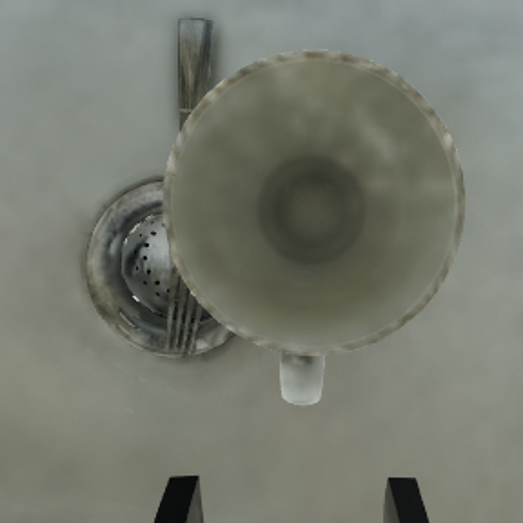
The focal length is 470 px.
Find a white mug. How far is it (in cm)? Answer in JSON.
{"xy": [275, 177], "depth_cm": 27.7}
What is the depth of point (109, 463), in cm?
29.7
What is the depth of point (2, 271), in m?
0.29
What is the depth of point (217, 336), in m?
0.30
